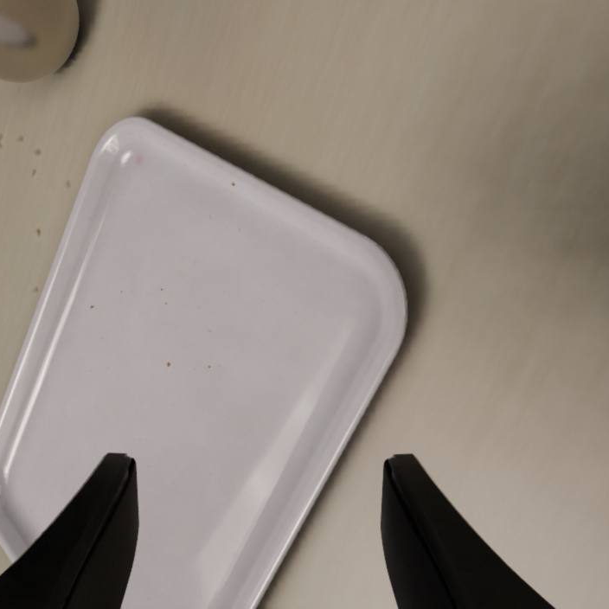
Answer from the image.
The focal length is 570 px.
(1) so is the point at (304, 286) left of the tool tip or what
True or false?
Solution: false
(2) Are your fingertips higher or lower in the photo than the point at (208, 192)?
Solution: lower
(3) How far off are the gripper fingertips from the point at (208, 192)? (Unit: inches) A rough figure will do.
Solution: approx. 7 in
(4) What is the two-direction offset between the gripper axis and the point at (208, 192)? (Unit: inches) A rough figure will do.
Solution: left: 1 in; up: 1 in
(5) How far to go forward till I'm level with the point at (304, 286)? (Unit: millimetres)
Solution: approx. 117 mm
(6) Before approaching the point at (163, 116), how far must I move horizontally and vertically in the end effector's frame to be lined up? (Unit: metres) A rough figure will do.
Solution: left: 0.05 m; up: 0.05 m
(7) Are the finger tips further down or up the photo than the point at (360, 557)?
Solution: up
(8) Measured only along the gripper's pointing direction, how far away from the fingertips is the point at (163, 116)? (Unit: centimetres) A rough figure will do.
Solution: approx. 21 cm
